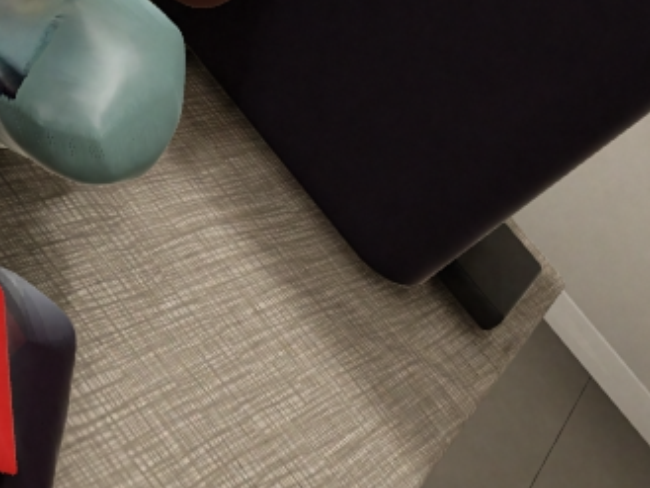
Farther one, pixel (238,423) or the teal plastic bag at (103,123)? pixel (238,423)
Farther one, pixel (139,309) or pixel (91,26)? pixel (139,309)
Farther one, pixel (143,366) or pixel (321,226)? pixel (321,226)
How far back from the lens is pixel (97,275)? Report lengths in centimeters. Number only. 57.8
